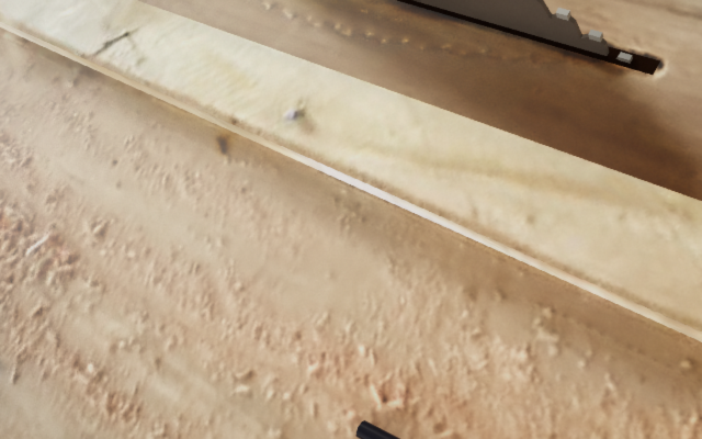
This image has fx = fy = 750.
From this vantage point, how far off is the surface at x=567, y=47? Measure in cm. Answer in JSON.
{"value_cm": 38.8}
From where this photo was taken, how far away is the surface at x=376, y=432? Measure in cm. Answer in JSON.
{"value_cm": 35.6}
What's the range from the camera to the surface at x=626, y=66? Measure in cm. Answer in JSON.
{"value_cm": 37.2}
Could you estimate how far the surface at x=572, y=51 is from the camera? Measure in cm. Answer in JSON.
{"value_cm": 38.7}
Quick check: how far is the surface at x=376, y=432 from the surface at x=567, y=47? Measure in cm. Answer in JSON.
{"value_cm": 21.8}
